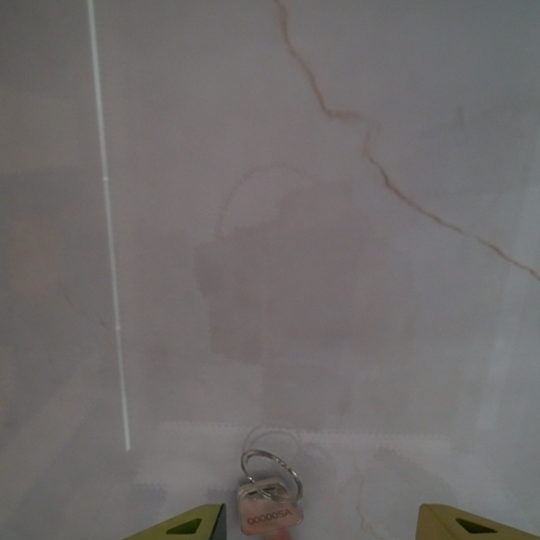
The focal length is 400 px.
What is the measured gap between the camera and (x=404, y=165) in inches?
4.31

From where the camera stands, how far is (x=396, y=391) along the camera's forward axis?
0.13 m

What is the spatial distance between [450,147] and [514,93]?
0.02 meters

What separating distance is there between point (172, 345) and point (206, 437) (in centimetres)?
3.6

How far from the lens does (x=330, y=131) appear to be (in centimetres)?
10.8

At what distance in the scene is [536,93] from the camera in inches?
4.04

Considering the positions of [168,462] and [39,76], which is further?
[168,462]

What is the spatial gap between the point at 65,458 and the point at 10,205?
0.09m

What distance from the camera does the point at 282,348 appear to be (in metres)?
0.13

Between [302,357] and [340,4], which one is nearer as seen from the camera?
[340,4]

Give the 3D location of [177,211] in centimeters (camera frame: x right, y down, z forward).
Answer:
(-2.7, -1.7, 11.6)

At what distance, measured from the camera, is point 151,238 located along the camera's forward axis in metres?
0.12

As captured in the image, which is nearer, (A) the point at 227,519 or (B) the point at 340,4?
(B) the point at 340,4

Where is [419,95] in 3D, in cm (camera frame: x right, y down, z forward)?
(3.8, -4.5, 10.4)

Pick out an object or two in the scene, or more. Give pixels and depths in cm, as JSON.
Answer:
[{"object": "large key", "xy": [271, 505], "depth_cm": 14.2}]

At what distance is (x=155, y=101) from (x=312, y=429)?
11.2 cm

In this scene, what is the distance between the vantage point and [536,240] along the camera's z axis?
11.3cm

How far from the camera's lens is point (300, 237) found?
0.12 metres
